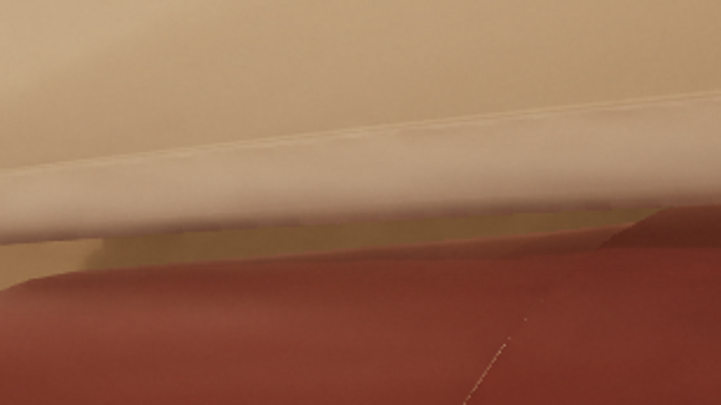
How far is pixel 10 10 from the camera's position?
248mm

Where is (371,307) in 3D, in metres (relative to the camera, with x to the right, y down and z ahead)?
(0.001, 0.005, 0.095)

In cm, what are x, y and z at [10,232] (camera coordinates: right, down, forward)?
(-2.1, 0.2, 11.6)

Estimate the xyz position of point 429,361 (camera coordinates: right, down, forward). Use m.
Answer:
(0.003, 0.007, 0.088)

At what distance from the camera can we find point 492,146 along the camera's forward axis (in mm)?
90

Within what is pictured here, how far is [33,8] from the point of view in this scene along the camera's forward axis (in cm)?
24.0

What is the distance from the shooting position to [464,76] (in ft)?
0.358

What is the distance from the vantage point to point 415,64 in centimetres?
11.7

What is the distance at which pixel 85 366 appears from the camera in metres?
0.100

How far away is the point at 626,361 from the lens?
81 mm

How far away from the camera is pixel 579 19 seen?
0.113m

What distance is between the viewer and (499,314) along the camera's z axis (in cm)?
9.0
